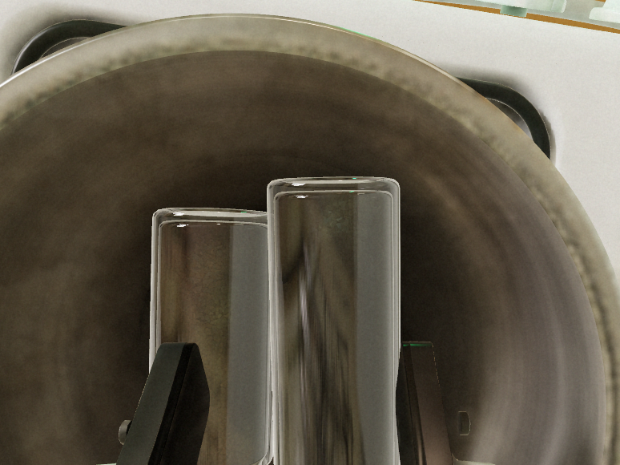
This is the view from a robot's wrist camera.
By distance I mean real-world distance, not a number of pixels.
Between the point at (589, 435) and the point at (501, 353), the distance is 44 millimetres.
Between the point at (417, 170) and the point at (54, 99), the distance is 96 millimetres.
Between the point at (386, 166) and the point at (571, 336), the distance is 73 millimetres.
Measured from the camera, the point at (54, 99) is 119 millimetres away.
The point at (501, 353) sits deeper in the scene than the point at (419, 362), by 63 millimetres.
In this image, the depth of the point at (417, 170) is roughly 161 millimetres.
